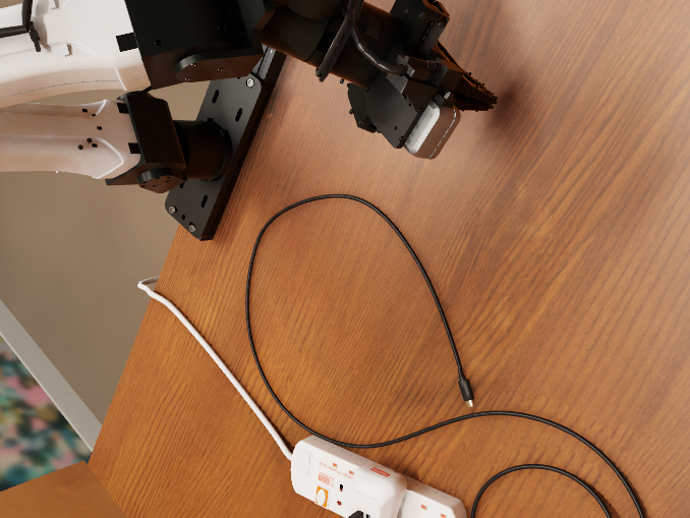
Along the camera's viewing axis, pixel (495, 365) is 67.1 cm out.
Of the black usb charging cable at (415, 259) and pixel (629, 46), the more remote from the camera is the black usb charging cable at (415, 259).
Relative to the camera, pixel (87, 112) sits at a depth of 64.6 cm.
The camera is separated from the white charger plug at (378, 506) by 69.5 cm.
